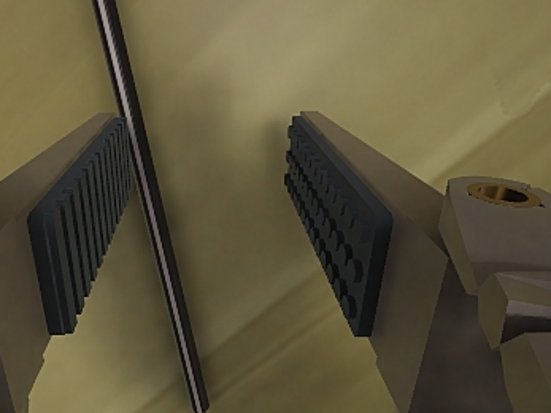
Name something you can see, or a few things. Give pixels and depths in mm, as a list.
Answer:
- black pencil [156,231]: 141 mm

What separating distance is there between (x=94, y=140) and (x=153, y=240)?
0.235 ft

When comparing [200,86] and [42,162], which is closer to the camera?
[42,162]

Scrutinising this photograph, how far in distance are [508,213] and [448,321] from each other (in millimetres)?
12

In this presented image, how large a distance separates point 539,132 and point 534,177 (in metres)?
0.01

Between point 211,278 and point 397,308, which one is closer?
point 397,308

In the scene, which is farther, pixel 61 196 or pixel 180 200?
pixel 180 200

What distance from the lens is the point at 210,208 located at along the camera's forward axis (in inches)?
5.82

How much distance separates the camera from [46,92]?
0.13 m

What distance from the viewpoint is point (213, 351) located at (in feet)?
0.54

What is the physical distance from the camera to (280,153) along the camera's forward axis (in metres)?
0.14

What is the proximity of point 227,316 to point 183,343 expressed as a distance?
19 mm

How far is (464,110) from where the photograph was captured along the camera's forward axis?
14.8 centimetres

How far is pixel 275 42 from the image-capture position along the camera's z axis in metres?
0.14

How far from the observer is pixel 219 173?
0.14 m

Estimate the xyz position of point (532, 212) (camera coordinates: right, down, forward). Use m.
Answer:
(0.022, 0.000, 0.042)

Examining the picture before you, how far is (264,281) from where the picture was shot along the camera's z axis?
15.8 centimetres

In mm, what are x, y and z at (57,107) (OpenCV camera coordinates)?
(-76, -34, 132)
